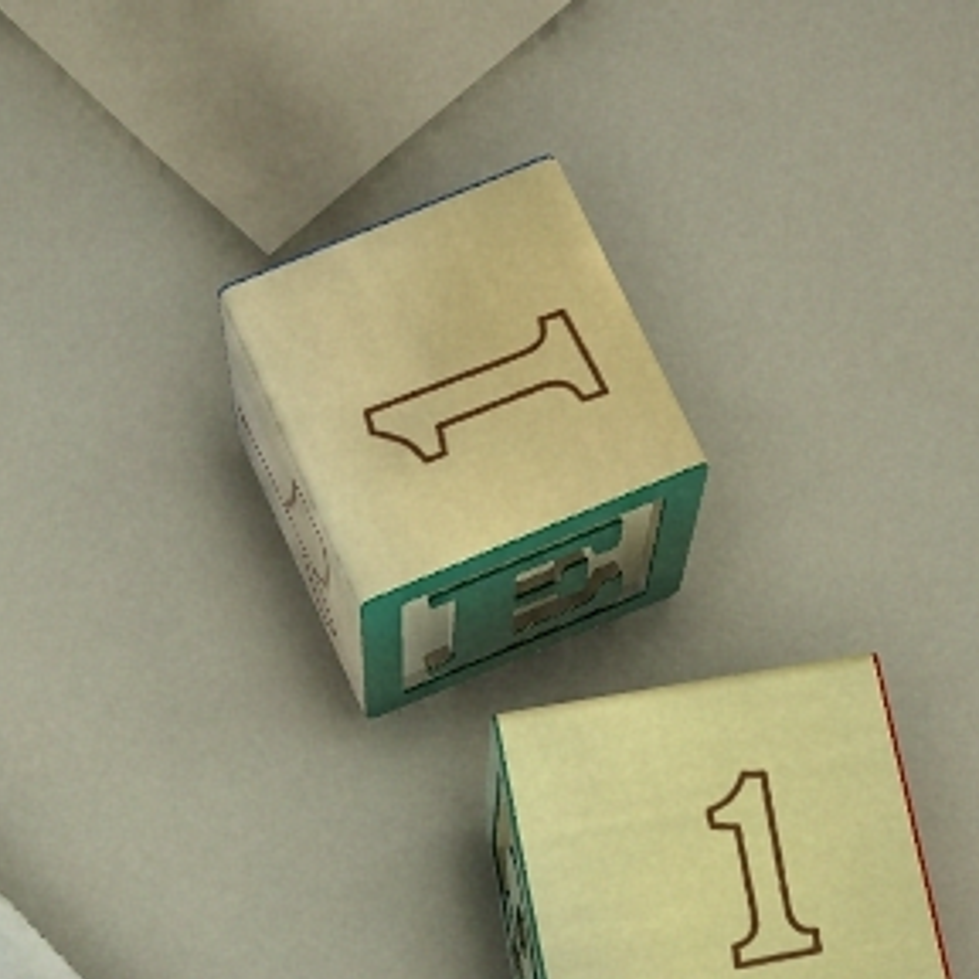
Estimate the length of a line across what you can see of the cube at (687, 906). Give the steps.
Actual size ≈ 3.4 cm
Edge pixels: (506, 937), (924, 867)
Apparent size = √((924 − 506)² + (937 − 867)²) = 424 px
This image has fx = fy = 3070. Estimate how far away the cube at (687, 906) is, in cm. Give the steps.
Depth = focal length × actual size ÷ apparent size = 3070 × 3.4 ÷ 424 = 24.6 cm
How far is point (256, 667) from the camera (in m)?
0.271
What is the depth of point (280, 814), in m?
0.267
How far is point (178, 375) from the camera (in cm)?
27.9
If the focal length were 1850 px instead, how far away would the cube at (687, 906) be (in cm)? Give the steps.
Depth = focal length × actual size ÷ apparent size = 1850 × 3.4 ÷ 424 = 14.8 cm
